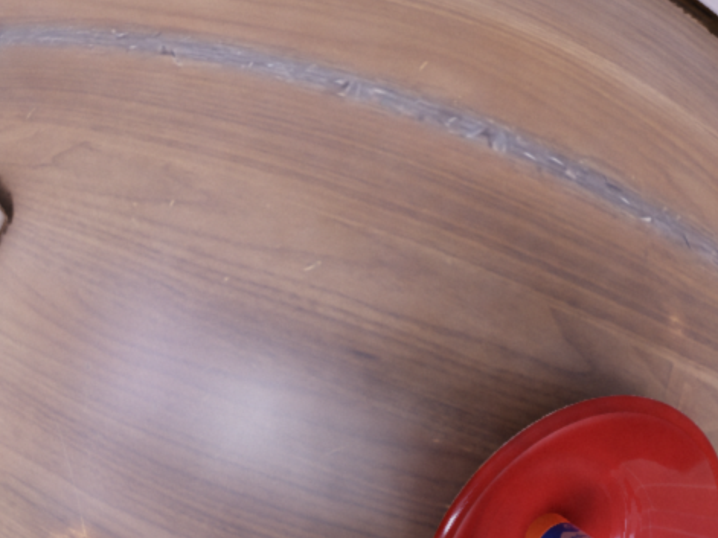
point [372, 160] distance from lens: 23 cm
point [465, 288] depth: 22 cm
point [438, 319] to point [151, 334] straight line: 14 cm
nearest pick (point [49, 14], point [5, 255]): point [5, 255]
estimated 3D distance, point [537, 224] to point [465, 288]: 5 cm
